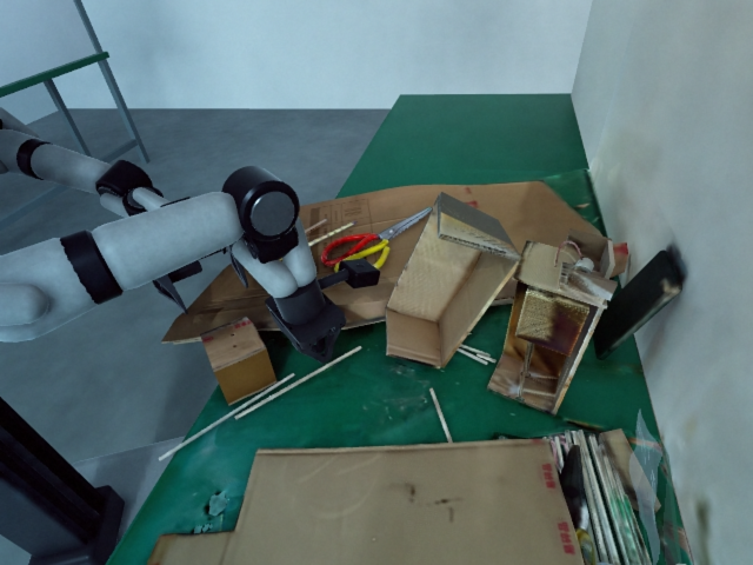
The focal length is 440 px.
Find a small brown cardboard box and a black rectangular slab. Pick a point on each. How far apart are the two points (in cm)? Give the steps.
Small brown cardboard box: pixel (247, 350), depth ≈ 58.0 cm
Black rectangular slab: pixel (639, 311), depth ≈ 55.6 cm
Offset across the image ≈ 50.7 cm
Depth offset = 58.0 - 55.6 = 2.4 cm
Straight-line distance = √(offset across the image² + depth offset²) = √(50.7² + 2.4²) = 50.8 cm
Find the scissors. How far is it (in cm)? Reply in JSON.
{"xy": [404, 225], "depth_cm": 80.3}
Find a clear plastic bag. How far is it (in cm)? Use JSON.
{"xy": [662, 509], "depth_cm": 39.1}
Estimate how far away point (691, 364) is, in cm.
46.7
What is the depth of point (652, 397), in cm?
55.2
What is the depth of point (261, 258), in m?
0.48
